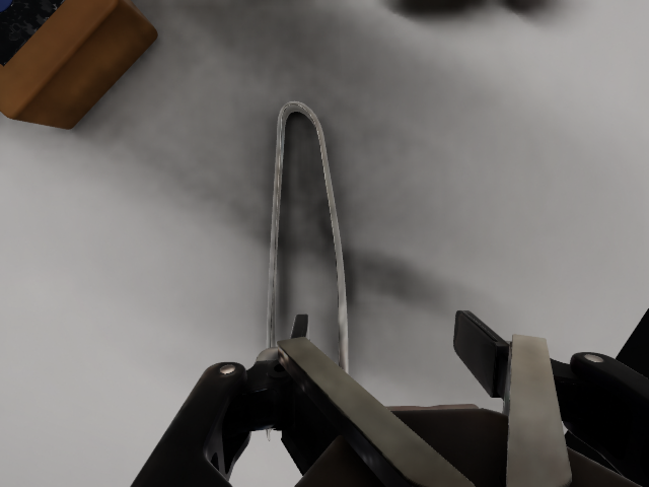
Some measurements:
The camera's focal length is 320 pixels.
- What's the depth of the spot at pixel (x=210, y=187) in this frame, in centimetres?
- Its depth is about 21.7 cm.
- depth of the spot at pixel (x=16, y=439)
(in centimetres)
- Depth: 25.6 cm.
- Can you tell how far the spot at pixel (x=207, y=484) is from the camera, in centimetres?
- I'd say 6.8 cm.
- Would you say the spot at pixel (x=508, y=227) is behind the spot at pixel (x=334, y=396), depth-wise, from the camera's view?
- Yes.
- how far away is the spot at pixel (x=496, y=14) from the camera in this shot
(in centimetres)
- 19.6 cm.
